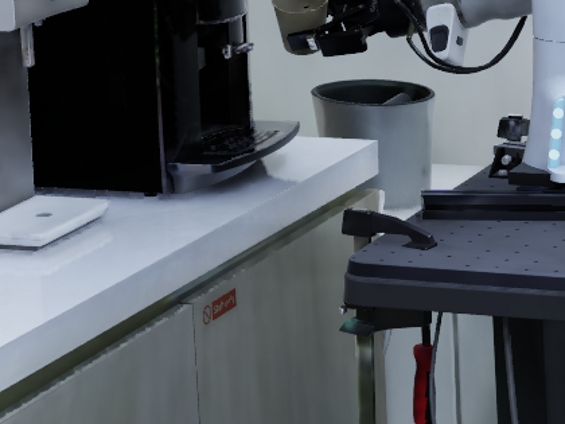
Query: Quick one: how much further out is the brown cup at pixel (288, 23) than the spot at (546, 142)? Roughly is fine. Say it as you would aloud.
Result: Forty-six centimetres.
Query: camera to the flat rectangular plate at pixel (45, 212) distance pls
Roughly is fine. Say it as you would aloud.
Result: Three hundred eighteen centimetres.
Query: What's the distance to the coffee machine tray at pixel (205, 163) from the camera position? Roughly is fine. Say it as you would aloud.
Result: Three hundred thirty centimetres.
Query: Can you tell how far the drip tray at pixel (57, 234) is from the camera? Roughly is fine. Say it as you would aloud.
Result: Three hundred eleven centimetres.
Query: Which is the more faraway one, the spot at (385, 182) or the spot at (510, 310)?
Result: The spot at (385, 182).
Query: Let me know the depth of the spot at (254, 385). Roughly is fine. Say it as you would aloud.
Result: Three hundred thirty-one centimetres.
